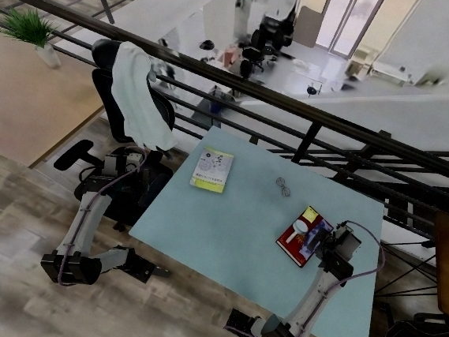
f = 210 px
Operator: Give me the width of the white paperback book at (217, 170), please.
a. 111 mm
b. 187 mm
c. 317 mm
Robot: b.
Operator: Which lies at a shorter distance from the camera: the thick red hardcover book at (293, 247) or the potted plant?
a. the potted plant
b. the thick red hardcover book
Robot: b.
